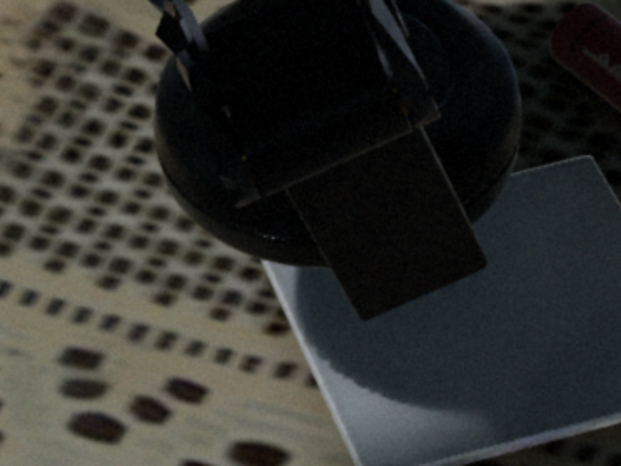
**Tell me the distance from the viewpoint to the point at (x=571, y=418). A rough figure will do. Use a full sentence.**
The range from the camera to the point at (x=571, y=418) is 59cm.

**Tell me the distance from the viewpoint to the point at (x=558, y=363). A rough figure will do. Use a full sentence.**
The range from the camera to the point at (x=558, y=363) is 60cm.

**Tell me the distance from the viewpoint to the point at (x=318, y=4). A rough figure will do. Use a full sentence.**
The range from the camera to the point at (x=318, y=4) is 50cm.

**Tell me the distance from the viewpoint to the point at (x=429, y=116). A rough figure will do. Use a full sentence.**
The range from the camera to the point at (x=429, y=116) is 48cm.

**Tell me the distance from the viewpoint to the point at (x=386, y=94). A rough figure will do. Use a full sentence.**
The range from the camera to the point at (x=386, y=94) is 48cm.

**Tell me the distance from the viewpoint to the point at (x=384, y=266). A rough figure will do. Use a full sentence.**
The range from the camera to the point at (x=384, y=266) is 54cm.

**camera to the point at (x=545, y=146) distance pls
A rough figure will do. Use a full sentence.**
The point at (x=545, y=146) is at a depth of 65cm.

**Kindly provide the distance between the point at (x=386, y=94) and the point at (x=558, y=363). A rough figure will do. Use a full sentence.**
The Euclidean distance from the point at (x=386, y=94) to the point at (x=558, y=363) measures 13cm.

